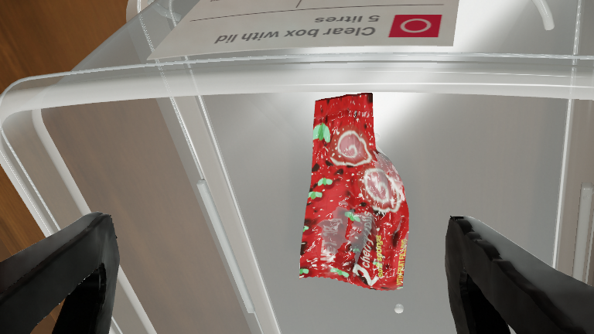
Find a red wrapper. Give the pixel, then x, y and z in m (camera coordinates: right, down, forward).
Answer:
(340, 149), at (0.019, -0.008, 0.279)

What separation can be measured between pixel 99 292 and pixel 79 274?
15mm

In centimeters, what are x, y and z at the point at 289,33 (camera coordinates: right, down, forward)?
(-0.2, -3.6, 17.0)

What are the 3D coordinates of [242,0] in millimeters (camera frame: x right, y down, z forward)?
(-17, -52, 199)

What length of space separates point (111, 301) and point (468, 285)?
77mm

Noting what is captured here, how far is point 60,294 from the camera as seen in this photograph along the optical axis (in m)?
0.113

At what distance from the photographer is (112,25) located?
0.286m

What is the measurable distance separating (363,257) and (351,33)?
18.5 cm

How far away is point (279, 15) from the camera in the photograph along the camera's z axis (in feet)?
0.598

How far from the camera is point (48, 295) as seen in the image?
4.26 inches

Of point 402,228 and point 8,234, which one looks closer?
point 402,228

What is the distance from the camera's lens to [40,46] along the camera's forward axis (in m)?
0.304

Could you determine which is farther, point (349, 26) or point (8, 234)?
point (8, 234)

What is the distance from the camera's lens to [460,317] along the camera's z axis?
13.5cm

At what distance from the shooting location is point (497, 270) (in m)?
0.110

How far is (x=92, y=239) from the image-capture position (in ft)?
0.420

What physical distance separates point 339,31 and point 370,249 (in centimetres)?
17.7

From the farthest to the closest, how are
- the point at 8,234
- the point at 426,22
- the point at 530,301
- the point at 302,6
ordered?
1. the point at 8,234
2. the point at 302,6
3. the point at 426,22
4. the point at 530,301
